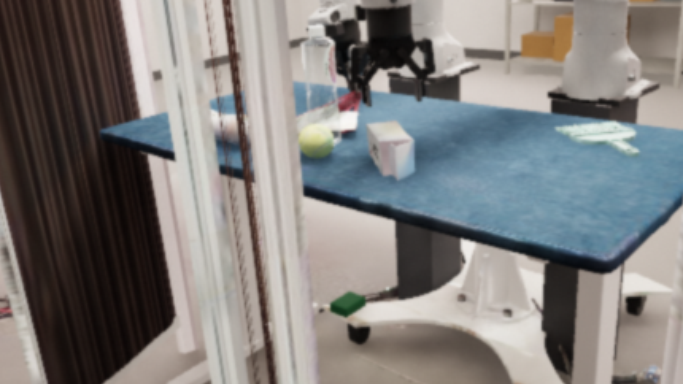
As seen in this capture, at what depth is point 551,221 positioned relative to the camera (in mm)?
965

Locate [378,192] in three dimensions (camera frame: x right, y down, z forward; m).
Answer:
(0.060, 0.001, 1.113)

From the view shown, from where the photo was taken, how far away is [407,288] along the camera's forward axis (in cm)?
215.0

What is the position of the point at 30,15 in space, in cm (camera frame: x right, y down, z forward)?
(-63.1, -36.0, 140.0)

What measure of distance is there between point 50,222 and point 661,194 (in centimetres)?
119.8

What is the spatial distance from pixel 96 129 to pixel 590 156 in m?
1.072

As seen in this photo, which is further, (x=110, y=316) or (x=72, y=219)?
(x=110, y=316)

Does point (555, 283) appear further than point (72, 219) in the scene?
Yes

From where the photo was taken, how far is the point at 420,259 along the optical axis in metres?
2.072

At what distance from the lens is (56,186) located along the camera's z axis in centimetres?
150.1

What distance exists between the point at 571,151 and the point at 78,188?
1.052 meters

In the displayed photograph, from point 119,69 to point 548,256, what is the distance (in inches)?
45.81

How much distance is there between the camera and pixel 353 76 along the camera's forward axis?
1156 mm

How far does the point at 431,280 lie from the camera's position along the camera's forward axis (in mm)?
2064

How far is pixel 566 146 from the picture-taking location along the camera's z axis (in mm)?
1269

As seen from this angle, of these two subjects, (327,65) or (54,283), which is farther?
(54,283)

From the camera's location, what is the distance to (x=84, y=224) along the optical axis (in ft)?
5.207

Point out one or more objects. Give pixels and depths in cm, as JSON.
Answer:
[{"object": "yellow green tennis ball", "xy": [318, 137], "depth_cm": 126.4}, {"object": "white cardboard box", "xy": [399, 149], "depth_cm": 114.4}, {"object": "green power supply", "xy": [350, 303], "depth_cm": 195.6}, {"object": "light green dustpan brush", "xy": [620, 140], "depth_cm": 125.9}, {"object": "clear plastic bottle", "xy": [321, 84], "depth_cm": 131.8}]
